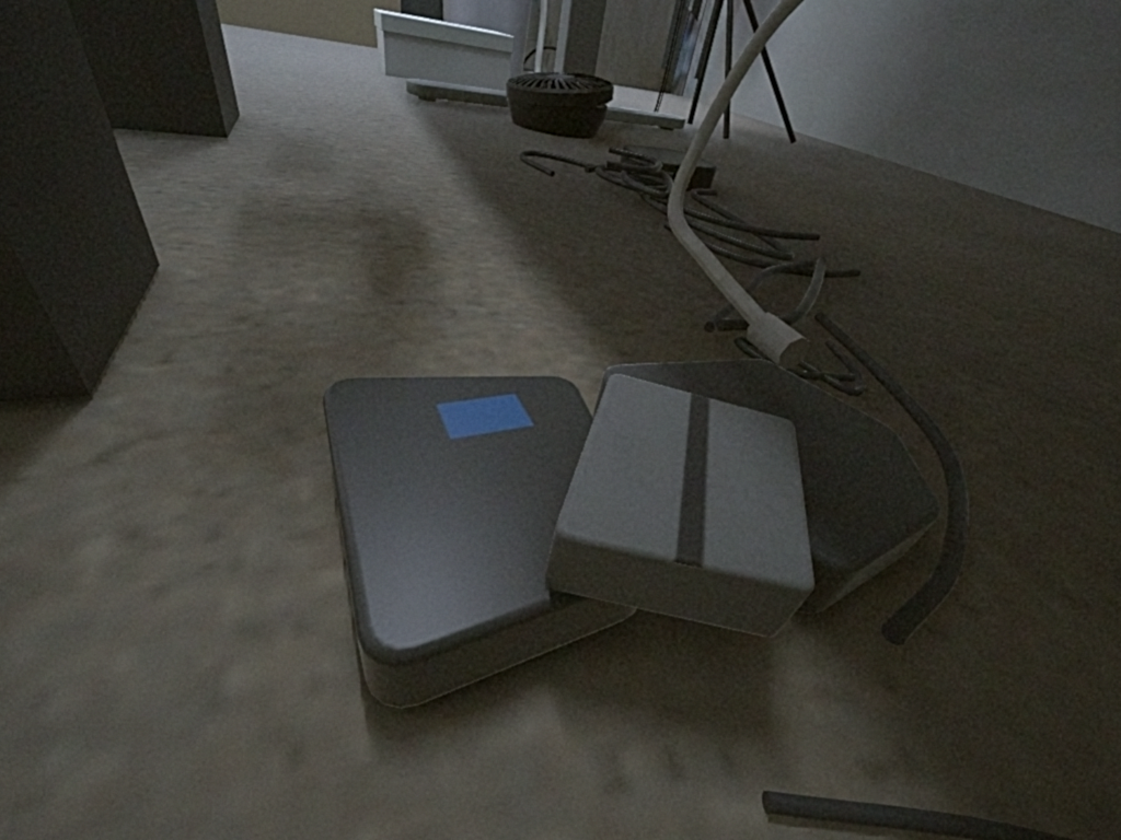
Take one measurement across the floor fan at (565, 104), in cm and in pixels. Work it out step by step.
Real size ≈ 19.1 cm
Endpoints: (507, 98), (607, 109)
Apparent size = √((607 − 507)² + (109 − 98)²) = 101 px
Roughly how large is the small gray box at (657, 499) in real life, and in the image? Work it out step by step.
Real size ≈ 6.8 cm
Endpoints: (572, 478), (808, 537)
Apparent size = √((808 − 572)² + (537 − 478)²) = 243 px
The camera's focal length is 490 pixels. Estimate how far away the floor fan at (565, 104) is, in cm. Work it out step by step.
Distance = focal length × real size ÷ apparent size = 490 × 19.1 ÷ 101 = 92.7 cm
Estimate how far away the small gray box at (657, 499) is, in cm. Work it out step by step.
Distance = focal length × real size ÷ apparent size = 490 × 6.8 ÷ 243 = 13.7 cm
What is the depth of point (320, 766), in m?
0.126
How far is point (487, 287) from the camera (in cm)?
36.5
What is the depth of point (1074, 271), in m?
0.706
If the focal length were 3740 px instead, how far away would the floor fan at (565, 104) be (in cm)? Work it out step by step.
Distance = focal length × real size ÷ apparent size = 3740 × 19.1 ÷ 101 = 707.3 cm
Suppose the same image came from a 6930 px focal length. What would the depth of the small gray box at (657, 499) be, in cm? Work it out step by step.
Distance = focal length × real size ÷ apparent size = 6930 × 6.8 ÷ 243 = 193.9 cm
